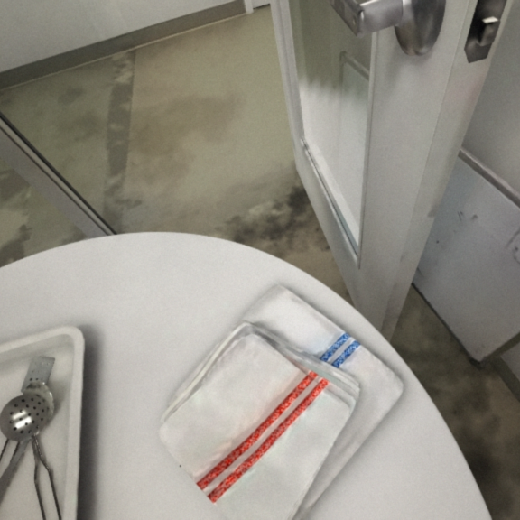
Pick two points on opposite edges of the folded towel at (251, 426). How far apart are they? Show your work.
True span ≈ 16.6 cm
Edge pixels: (185, 389), (321, 465)
Span in pixels = √((321 − 185)² + (465 − 389)²) = 156 px
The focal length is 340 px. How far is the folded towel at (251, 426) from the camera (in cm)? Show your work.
Depth = focal length × true span ÷ span in pixels = 340 × 16.6 ÷ 156 = 36.2 cm
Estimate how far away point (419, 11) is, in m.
0.308
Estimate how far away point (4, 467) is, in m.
0.372
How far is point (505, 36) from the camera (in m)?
0.583
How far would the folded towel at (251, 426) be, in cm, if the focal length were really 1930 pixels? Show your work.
Depth = focal length × true span ÷ span in pixels = 1930 × 16.6 ÷ 156 = 205.4 cm
